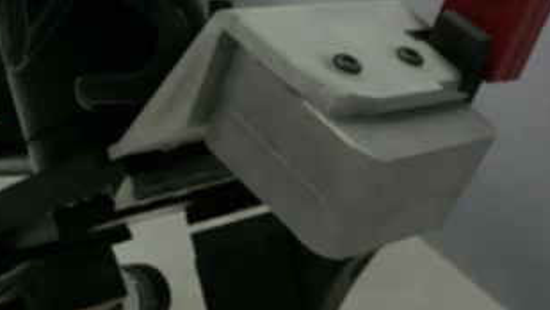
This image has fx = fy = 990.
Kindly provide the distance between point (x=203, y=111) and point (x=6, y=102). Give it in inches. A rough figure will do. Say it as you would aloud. nineteen inches
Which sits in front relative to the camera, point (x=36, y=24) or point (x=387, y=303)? point (x=36, y=24)
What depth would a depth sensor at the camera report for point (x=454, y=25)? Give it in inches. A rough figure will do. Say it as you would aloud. eight inches
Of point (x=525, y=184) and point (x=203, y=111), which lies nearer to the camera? point (x=203, y=111)
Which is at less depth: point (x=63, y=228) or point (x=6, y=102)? point (x=63, y=228)
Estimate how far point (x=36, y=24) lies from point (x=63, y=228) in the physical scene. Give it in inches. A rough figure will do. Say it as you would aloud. two inches
